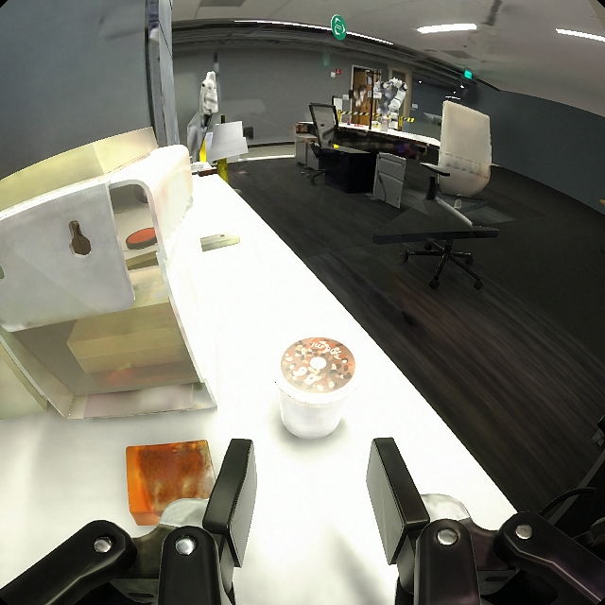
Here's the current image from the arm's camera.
the small cup at pixel (313, 363) grip opening (centimeters) = 4.3
estimated 3D distance, the small cup at pixel (313, 363) to the white box at pixel (137, 365) (centimeters) = 10.4
viewer distance to the small cup at pixel (313, 363) (centimeters) = 14.0
